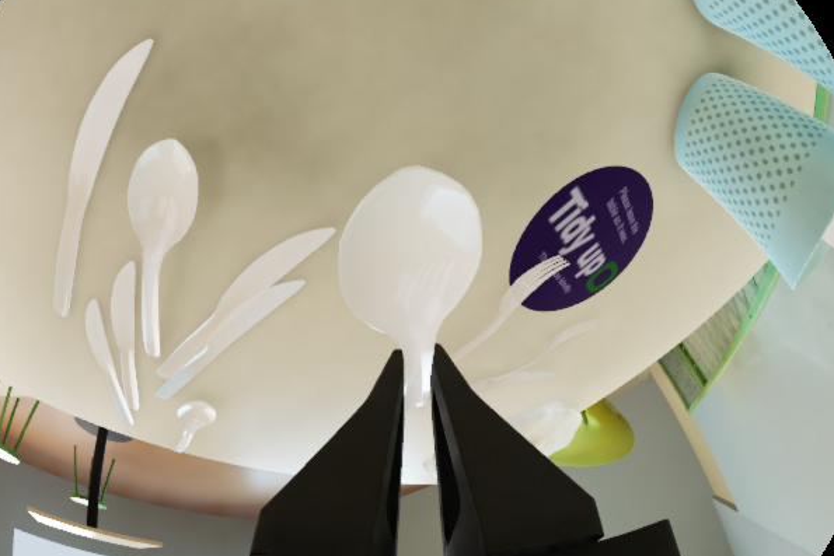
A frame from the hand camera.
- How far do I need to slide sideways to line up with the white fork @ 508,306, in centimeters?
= right by 6.4
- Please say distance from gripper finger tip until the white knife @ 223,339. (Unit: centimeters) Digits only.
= 12.7
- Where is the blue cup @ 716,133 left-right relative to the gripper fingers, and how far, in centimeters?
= right by 16.0
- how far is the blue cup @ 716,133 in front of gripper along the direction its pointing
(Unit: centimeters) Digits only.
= 5.8
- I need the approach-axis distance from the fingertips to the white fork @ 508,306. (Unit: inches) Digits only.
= 3.6
